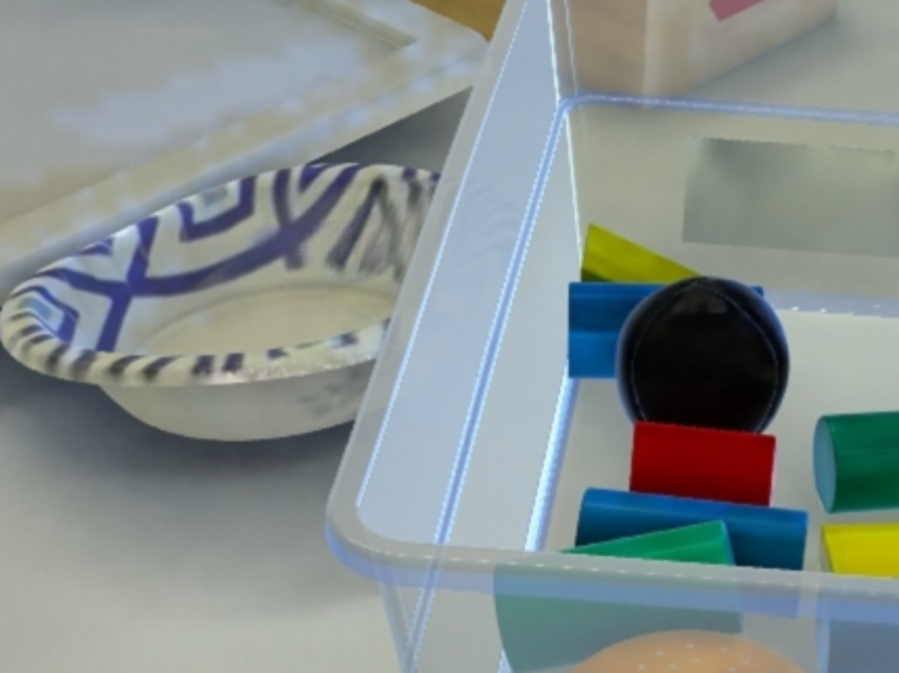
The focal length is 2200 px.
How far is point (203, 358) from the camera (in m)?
0.59
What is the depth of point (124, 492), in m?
0.63
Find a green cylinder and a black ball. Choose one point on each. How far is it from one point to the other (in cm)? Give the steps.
Green cylinder: pixel (877, 469), depth ≈ 61.9 cm
Black ball: pixel (730, 343), depth ≈ 62.0 cm
Offset in the image plane ≈ 5.4 cm
Depth offset = 62.0 - 61.9 = 0.1 cm
Total distance = √(offset in the image plane² + depth offset²) = √(5.4² + 0.1²) = 5.4 cm
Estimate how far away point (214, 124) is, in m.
0.75
